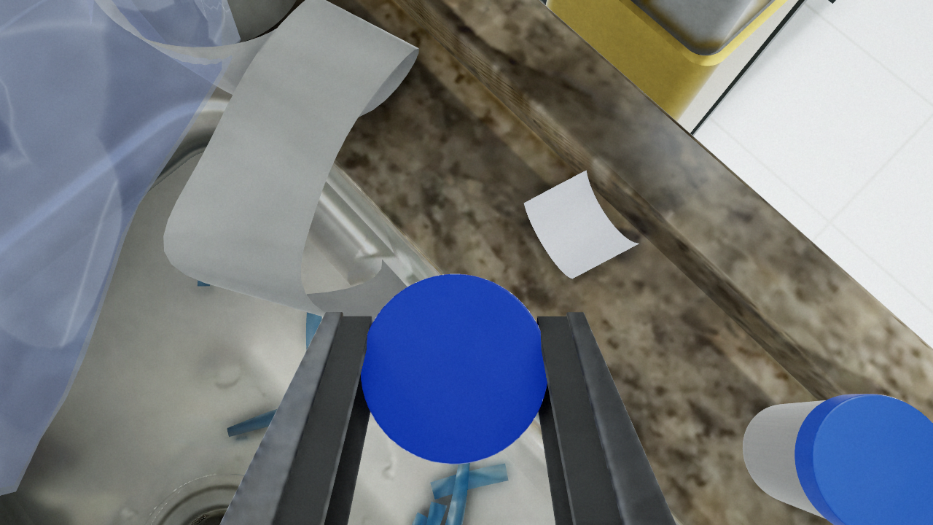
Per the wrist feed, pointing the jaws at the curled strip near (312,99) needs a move up.
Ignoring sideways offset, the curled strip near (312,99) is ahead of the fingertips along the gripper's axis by 0.12 m.
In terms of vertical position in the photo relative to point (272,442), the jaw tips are further up.
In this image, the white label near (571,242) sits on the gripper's right.
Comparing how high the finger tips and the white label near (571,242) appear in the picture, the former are lower.
